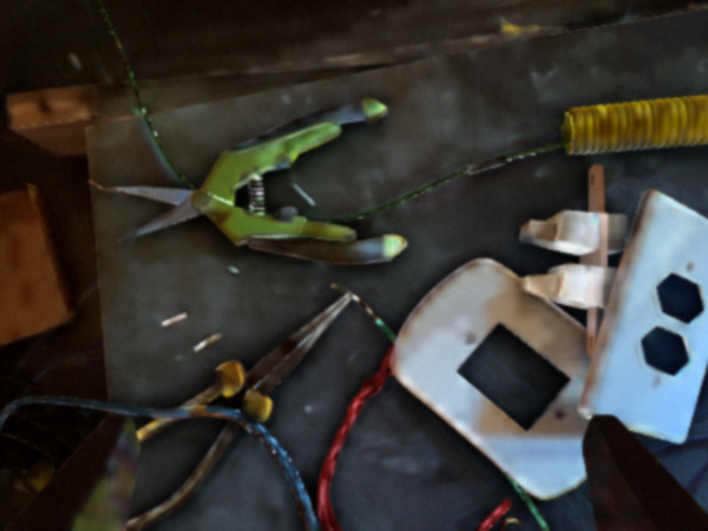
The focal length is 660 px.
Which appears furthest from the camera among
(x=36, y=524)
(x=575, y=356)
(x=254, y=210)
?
(x=254, y=210)

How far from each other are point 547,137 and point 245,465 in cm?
24.4

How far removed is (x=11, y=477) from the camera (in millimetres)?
439

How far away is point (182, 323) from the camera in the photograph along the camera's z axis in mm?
365

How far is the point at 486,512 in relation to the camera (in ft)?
1.157

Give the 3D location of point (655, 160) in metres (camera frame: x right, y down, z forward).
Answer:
(0.165, -0.058, 0.365)

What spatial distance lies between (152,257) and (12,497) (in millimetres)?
207

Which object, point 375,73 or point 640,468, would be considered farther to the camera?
point 375,73

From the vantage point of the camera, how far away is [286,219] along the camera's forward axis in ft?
1.157

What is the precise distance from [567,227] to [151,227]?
0.713 ft

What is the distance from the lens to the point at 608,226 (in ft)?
1.088

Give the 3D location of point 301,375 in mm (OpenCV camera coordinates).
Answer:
(-29, 60, 361)

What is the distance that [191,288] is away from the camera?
0.367 metres

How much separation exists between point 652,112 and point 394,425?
0.211 metres

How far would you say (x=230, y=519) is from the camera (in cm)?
35.6

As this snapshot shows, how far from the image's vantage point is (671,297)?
0.359 meters

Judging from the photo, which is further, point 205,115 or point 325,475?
point 205,115
